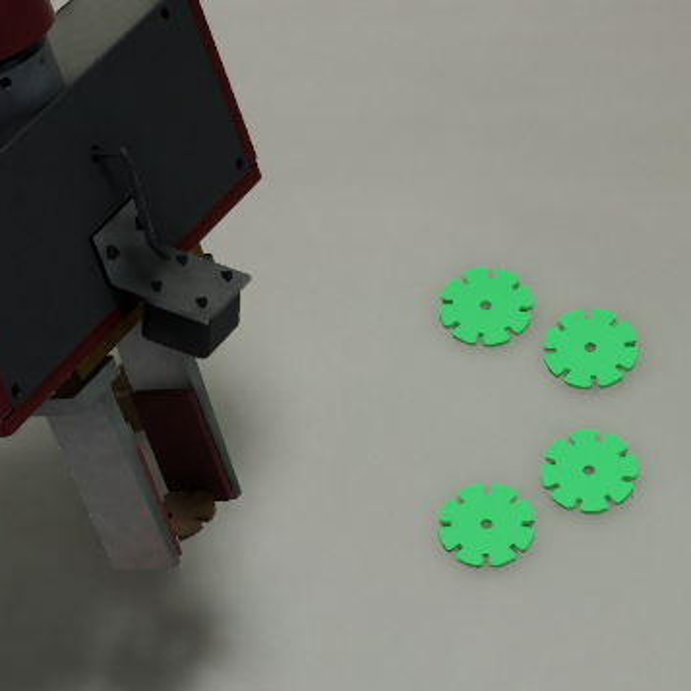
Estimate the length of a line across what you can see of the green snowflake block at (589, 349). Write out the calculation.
Real span ≈ 3.2 cm
Edge pixels: (544, 349), (636, 349)
Span in pixels = 636 - 544 = 92 px
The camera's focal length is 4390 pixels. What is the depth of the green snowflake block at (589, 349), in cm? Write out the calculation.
Distance from the camera = focal length × real span / span in pixels = 4390 × 3.2 / 92 = 152.7 cm
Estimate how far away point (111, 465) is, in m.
1.382
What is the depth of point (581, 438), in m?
1.512
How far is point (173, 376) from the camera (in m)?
1.409
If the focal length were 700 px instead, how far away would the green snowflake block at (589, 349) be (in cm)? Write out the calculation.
Distance from the camera = focal length × real span / span in pixels = 700 × 3.2 / 92 = 24.3 cm
